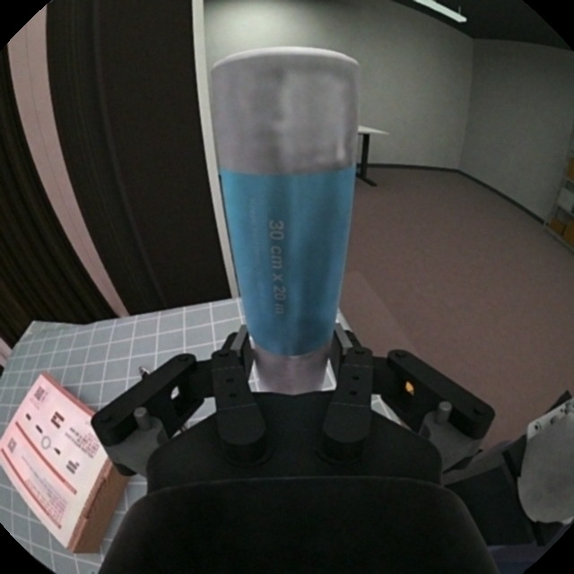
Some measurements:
point (181,460) depth: 5.2 cm
far object point (288,71) vs point (212,407): Point (212,407)
range to point (295,430): 6.7 cm
nearer to lens (point (322,339) / point (230,187)): Point (230,187)
distance between point (288,71) and point (181,460): 9.9 cm
Euclidean point (296,201)–point (322,339): 6.9 cm
line length point (295,430) to point (212,407): 26.2 cm
